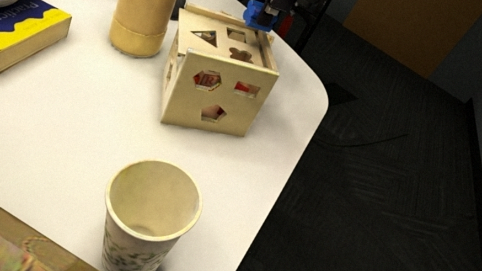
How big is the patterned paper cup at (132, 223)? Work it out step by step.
Physical size ≈ 12.1 cm
Opposite edges: (101, 261), (181, 166)
Size in pixels = √((181 − 101)² + (261 − 166)²) = 124 px
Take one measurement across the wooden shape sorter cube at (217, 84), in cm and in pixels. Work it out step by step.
Physical size ≈ 19.6 cm
Opposite edges: (205, 130), (236, 17)
Size in pixels = √((236 − 205)² + (130 − 17)²) = 117 px
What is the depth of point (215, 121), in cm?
60.5
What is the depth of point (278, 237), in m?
1.411
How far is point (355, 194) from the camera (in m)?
1.791
